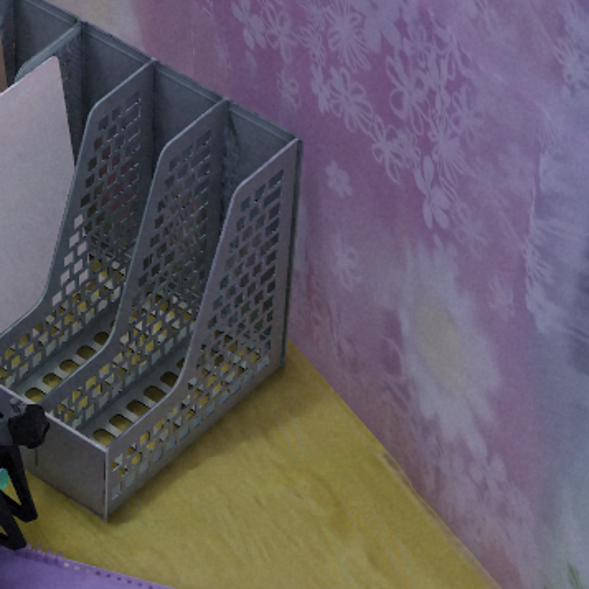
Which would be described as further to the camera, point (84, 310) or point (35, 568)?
point (84, 310)

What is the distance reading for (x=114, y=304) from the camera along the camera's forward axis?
9.919 ft

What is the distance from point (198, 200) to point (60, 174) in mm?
129

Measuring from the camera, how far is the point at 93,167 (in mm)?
3012

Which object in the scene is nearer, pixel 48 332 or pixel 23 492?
pixel 23 492

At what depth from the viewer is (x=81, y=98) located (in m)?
2.965

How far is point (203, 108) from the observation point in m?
2.861

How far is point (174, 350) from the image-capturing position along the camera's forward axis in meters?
2.983

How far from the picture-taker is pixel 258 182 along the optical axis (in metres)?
2.779

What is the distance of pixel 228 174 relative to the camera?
2.889 meters

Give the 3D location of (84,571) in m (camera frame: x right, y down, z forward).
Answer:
(-0.180, 0.238, 2.799)

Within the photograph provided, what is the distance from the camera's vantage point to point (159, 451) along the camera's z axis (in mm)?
2899

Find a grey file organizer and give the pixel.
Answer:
(146, 177)

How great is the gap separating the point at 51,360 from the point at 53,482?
0.495ft

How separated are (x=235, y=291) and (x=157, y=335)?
5.05 inches

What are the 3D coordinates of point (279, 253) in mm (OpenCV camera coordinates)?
(-13, -36, 2876)

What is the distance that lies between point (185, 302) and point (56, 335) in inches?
5.43
